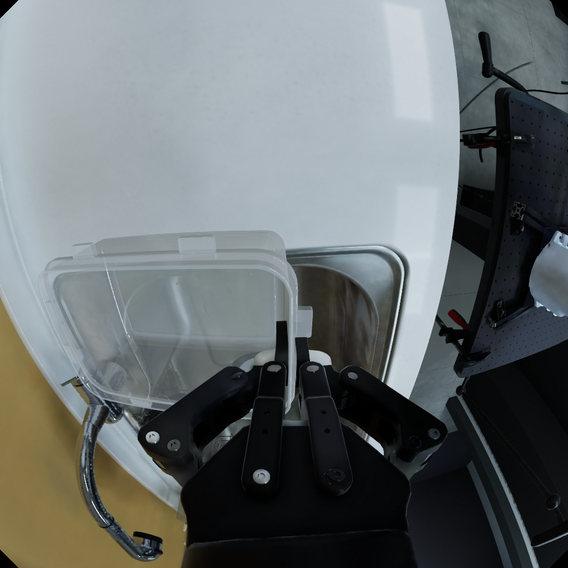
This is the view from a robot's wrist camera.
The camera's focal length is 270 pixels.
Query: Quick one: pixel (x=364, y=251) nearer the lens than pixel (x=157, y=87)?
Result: No.
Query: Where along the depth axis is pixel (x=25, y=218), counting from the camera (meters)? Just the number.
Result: 0.244
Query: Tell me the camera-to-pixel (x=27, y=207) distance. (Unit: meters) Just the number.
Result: 0.238
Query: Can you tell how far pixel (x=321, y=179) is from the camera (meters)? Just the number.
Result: 0.246
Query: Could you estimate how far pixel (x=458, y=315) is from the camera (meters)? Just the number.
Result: 0.650
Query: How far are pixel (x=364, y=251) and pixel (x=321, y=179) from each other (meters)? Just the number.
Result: 0.095
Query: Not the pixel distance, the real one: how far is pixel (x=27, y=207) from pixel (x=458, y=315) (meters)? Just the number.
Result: 0.966
